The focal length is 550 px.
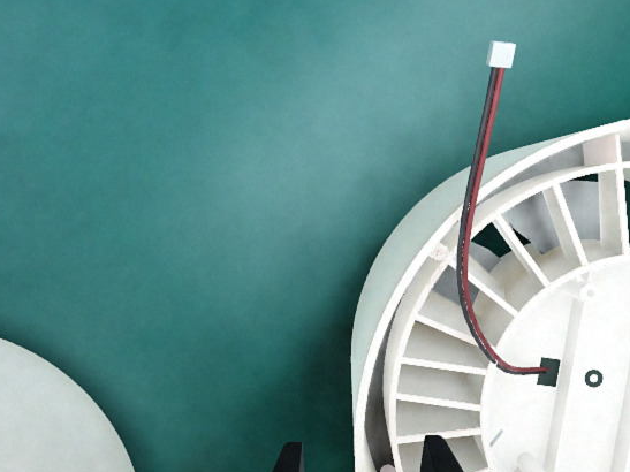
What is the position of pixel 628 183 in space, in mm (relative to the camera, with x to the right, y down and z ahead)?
(102, -17, 174)

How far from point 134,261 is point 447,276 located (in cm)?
9.9

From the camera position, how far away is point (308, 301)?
0.592ft

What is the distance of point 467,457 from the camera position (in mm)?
143

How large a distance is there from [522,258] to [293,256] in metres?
0.074

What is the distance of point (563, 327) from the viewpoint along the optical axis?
0.511 feet

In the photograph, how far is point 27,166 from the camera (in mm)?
178

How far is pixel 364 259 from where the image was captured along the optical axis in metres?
0.179

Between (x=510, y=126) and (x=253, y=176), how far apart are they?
84 mm

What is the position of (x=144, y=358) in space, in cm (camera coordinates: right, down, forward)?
(-5.5, 4.0, 18.4)

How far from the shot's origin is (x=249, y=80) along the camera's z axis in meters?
0.174

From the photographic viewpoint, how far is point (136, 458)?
187 millimetres

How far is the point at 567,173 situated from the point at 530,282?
2.9 centimetres

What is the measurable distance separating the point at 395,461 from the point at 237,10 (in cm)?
13.8

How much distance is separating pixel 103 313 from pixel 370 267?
88mm

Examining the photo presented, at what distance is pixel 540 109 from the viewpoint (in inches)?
6.78

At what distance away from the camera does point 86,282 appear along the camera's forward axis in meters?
0.182

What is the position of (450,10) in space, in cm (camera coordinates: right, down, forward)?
(4.3, -7.1, 17.0)
